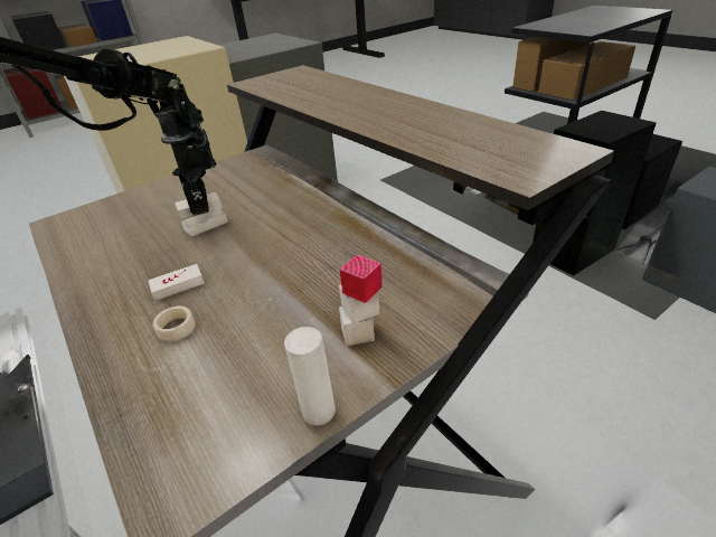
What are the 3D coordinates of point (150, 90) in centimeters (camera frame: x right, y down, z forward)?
(-24.1, -20.8, 51.8)

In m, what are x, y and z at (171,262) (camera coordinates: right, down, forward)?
(-0.254, -0.008, 0.608)

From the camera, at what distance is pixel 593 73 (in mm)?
1621

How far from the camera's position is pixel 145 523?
33.5 cm

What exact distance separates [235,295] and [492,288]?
303 millimetres

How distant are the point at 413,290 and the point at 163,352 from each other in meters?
0.283

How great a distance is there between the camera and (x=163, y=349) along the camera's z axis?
0.477 m

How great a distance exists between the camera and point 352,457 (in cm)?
42.6

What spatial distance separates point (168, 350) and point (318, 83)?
1.728ft

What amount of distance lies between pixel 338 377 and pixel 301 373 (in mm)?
90

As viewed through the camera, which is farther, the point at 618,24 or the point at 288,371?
the point at 618,24

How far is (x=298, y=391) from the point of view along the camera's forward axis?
14.43 inches

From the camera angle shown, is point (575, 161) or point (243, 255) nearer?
point (575, 161)

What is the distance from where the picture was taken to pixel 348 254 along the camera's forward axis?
23.22 inches

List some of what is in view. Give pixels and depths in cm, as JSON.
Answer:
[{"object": "wooden cuboid", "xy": [159, 292], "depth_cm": 53.9}, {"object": "wooden cylinder", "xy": [301, 339], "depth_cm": 34.5}, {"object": "red cube", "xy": [365, 270], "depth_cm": 41.2}, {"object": "wooden ring", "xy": [157, 321], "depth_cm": 49.0}, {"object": "plain wooden cube", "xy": [355, 313], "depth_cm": 43.4}, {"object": "plain wooden block", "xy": [363, 333], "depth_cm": 45.3}]

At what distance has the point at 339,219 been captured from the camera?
0.662 meters

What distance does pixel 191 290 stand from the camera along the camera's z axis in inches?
21.85

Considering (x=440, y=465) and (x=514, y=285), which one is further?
(x=440, y=465)
